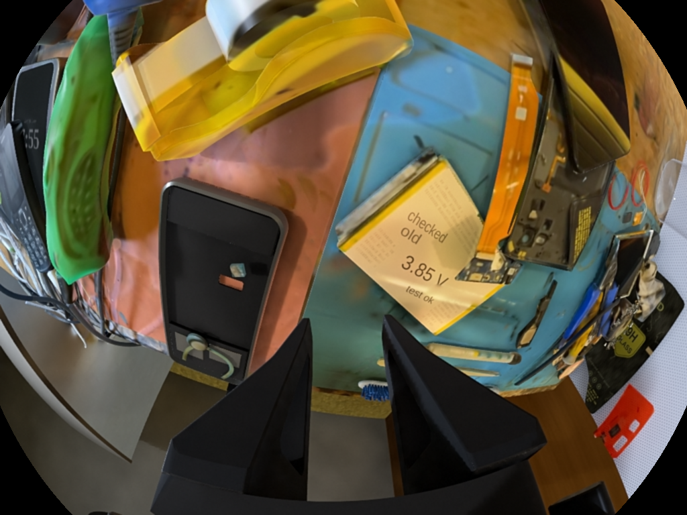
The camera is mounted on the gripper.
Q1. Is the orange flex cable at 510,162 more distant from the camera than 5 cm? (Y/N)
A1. Y

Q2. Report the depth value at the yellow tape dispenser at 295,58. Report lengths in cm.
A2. about 5.4 cm

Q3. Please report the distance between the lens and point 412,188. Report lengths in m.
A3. about 0.108 m

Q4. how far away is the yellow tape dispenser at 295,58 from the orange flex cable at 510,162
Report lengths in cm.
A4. about 10.6 cm

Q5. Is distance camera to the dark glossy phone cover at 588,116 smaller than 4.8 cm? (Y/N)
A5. N

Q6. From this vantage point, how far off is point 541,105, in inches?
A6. about 3.4 in

